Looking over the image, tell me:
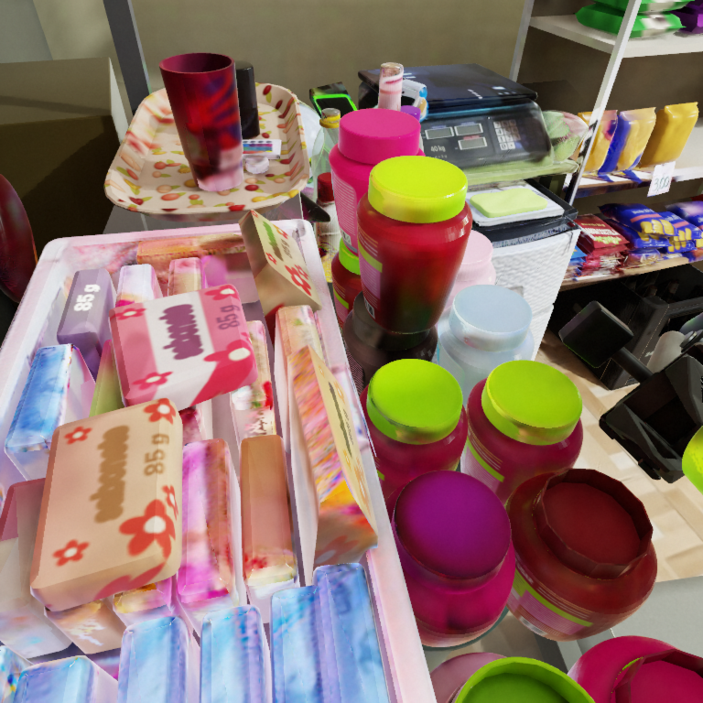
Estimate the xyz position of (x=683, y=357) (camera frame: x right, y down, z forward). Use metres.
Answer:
(0.248, 0.004, 0.377)

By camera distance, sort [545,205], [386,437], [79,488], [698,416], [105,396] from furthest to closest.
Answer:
[545,205]
[386,437]
[698,416]
[105,396]
[79,488]

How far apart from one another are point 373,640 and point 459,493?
0.685 ft

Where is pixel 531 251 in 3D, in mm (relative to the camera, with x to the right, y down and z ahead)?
(374, -209, 1051)

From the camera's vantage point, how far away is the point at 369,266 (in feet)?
1.552

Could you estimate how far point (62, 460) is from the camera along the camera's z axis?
222 millimetres

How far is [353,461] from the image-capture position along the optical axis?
220 mm

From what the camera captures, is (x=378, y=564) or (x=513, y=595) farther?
(x=513, y=595)

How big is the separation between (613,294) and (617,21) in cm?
76.8

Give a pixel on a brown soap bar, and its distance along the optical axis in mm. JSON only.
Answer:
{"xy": [258, 468], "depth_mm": 249}

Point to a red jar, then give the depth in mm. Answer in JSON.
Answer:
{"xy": [594, 572], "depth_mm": 362}

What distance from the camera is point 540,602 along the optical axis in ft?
1.311

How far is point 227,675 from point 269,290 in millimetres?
208

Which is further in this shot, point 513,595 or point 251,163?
point 251,163

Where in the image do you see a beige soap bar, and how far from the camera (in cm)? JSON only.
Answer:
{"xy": [136, 489], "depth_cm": 21.0}

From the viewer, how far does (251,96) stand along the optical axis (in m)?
0.640

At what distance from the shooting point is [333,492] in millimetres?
190

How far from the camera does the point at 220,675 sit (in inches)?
7.25

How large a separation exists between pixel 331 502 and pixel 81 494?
0.347 ft

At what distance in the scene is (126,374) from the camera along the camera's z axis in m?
0.256
